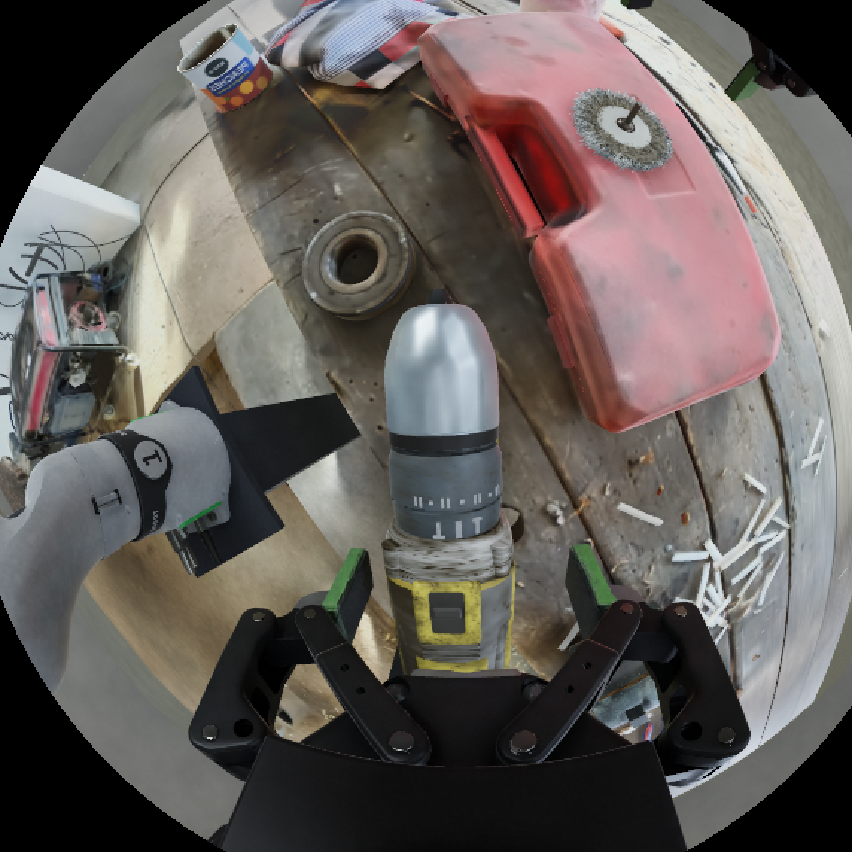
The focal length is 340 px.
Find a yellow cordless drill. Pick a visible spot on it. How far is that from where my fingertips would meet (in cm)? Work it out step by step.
Where the fingertips would meet: pixel (469, 552), depth ~ 14.9 cm
Yellow cordless drill: pixel (458, 496), depth ~ 10.8 cm
Forward = object depth - fingertip depth = 10.8 - 14.9 = -4.1 cm
Right of the fingertips ~ -0.6 cm
Down from the fingertips ~ -3.7 cm
Straight-line distance = sqrt(forward**2 + right**2 + down**2) = sqrt((-4.1)**2 + (-0.6)**2 + (-3.7)**2) = 5.6 cm
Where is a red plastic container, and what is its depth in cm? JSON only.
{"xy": [668, 264], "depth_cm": 21.4}
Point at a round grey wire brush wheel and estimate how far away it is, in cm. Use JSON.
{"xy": [617, 140], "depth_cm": 18.8}
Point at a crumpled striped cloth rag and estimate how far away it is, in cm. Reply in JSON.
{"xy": [386, 46], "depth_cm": 24.6}
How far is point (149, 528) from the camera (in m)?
0.229
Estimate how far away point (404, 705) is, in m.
0.064
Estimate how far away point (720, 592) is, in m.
0.348
